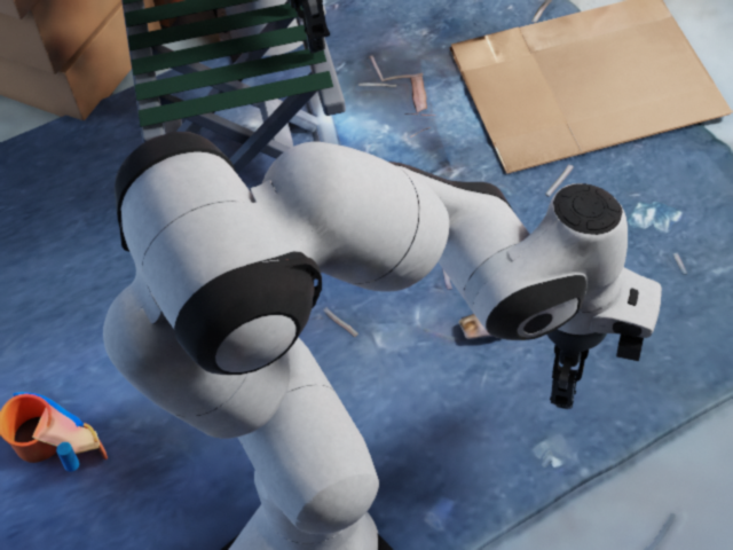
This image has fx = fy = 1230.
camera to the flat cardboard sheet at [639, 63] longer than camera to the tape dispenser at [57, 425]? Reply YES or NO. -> YES
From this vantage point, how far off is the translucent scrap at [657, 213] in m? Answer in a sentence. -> The translucent scrap at [657, 213] has a depth from the camera of 1.81m.
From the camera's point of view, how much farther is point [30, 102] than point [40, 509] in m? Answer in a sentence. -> Subtracting the depth of point [40, 509] from that of point [30, 102] gives 0.42m.
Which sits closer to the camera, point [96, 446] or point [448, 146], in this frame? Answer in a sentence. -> Comparing point [96, 446] with point [448, 146], the nearer to the camera is point [96, 446].
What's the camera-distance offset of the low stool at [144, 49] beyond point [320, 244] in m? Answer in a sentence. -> The low stool at [144, 49] is farther from the camera than point [320, 244] by 0.73m.
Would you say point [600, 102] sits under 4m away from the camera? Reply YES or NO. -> YES
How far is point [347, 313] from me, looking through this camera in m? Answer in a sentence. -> From the viewpoint of this photo, point [347, 313] is 1.75m away.
